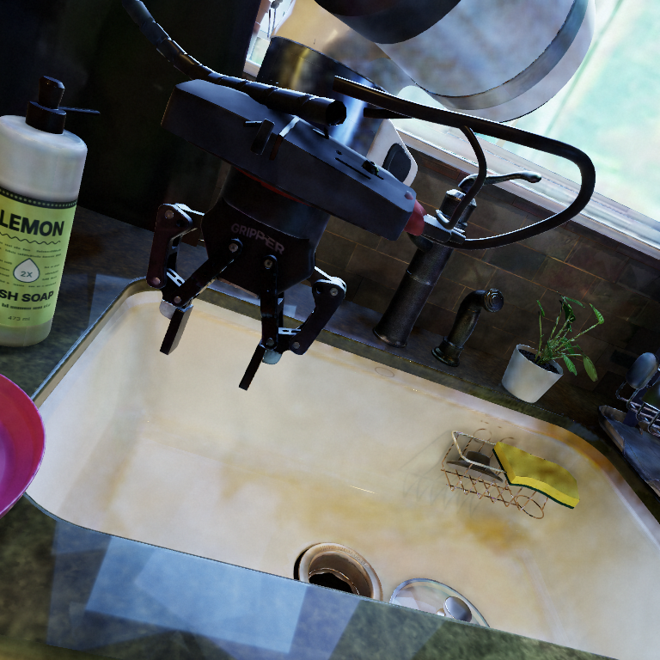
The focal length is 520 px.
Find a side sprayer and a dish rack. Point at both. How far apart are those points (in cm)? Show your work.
Side sprayer: at (461, 324), depth ≈ 77.3 cm
Dish rack: at (639, 445), depth ≈ 79.1 cm
Offset across the image ≈ 33.4 cm
Depth offset = 79.1 - 77.3 = 1.8 cm
Total distance = sqrt(offset across the image^2 + depth offset^2) = sqrt(33.4^2 + 1.8^2) = 33.4 cm
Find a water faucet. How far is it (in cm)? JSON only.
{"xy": [404, 318], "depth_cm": 75.2}
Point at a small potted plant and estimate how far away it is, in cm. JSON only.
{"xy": [532, 367], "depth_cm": 75.8}
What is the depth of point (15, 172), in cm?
36.7
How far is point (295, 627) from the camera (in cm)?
31.8
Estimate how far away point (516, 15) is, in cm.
21.5
